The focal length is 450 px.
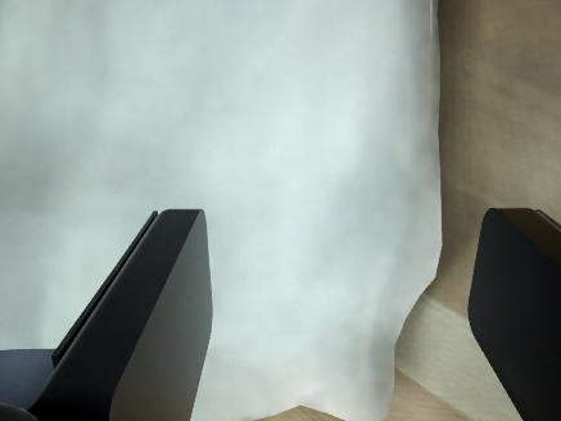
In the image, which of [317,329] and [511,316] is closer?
[511,316]

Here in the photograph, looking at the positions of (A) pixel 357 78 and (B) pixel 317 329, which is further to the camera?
(B) pixel 317 329

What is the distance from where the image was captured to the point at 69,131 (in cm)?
9.6

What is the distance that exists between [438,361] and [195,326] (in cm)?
8.3

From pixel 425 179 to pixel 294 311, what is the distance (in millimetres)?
47

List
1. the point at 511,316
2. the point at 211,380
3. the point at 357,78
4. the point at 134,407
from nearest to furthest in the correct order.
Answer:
the point at 134,407 < the point at 511,316 < the point at 357,78 < the point at 211,380

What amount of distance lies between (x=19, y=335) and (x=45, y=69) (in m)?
0.08

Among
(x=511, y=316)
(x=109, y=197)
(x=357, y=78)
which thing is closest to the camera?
(x=511, y=316)

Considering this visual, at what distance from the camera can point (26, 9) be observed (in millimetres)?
87

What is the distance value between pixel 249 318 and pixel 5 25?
87 mm

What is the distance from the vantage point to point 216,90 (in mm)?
94

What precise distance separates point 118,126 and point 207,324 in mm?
51

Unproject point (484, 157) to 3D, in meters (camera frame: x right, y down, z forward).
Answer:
(0.044, -0.011, 0.096)

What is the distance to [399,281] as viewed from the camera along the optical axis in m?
0.10

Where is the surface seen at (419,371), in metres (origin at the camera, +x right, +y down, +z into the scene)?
(0.038, 0.044, 0.124)

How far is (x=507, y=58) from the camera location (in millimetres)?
87

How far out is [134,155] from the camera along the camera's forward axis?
0.328ft

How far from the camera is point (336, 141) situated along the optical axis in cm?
8.8

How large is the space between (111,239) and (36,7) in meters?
0.05

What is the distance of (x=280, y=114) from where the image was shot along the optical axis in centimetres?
9.1

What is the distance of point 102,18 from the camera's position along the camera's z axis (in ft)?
0.29

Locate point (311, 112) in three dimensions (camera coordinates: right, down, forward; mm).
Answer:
(6, -19, 88)

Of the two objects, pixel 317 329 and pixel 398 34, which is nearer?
pixel 398 34
